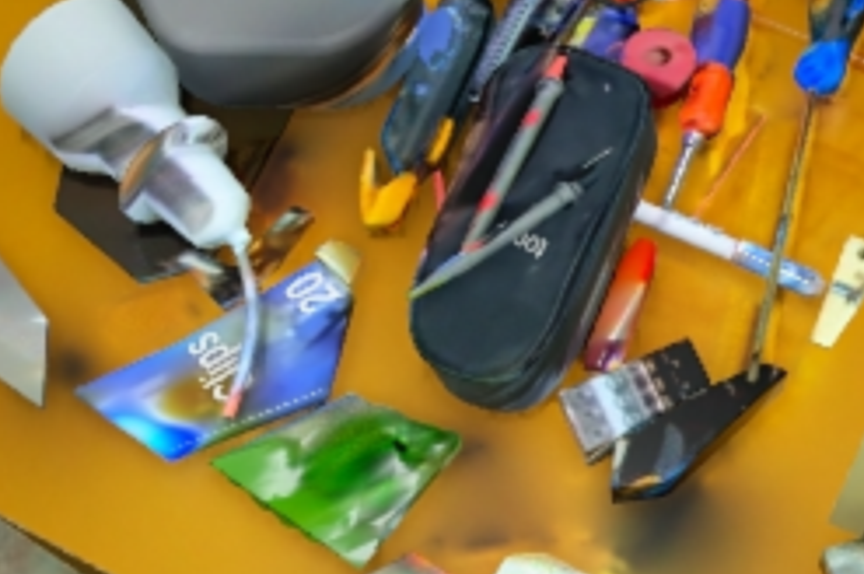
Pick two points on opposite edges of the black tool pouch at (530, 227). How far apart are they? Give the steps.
Physical size ~ 20.3 cm
Edges: (467, 402), (594, 54)
Apparent size = sqrt((594 - 467)**2 + (402 - 54)**2) = 370 px
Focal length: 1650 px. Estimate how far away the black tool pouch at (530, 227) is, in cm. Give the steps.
Depth = focal length * physical size / apparent size = 1650 * 20.3 / 370 = 90.5 cm
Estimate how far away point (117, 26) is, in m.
0.902
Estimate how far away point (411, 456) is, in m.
0.884
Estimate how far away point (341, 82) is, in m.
0.928
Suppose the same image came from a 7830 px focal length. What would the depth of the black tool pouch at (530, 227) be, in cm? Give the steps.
Depth = focal length * physical size / apparent size = 7830 * 20.3 / 370 = 429.6 cm
